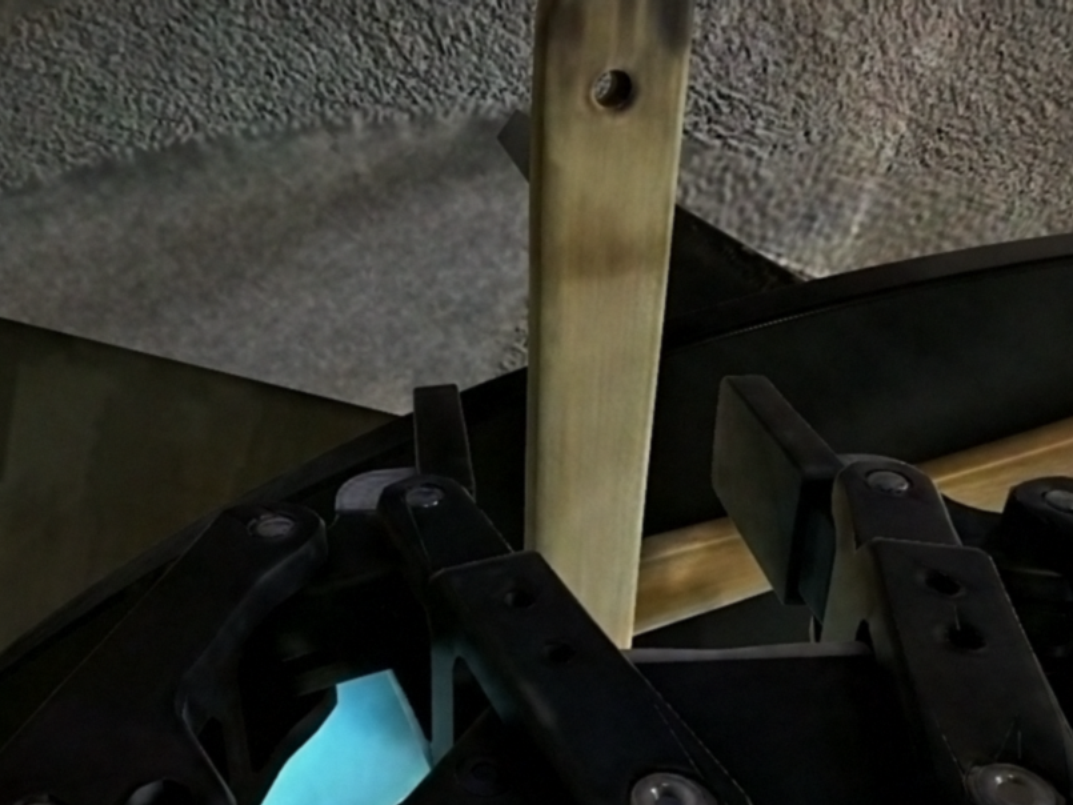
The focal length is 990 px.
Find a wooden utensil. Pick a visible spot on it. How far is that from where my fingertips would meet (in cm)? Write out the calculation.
Where the fingertips would meet: pixel (587, 426), depth ≈ 17.2 cm
Wooden utensil: pixel (584, 376), depth ≈ 18.7 cm
Forward = object depth - fingertip depth = 18.7 - 17.2 = 1.5 cm
Right of the fingertips ≈ 0.2 cm
Down from the fingertips ≈ -0.9 cm
Distance = √(forward² + right² + down²) = √(1.5² + 0.2² + (-0.9)²) = 1.8 cm
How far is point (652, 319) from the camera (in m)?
0.185
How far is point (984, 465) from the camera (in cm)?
21.4
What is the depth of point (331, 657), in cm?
12.4
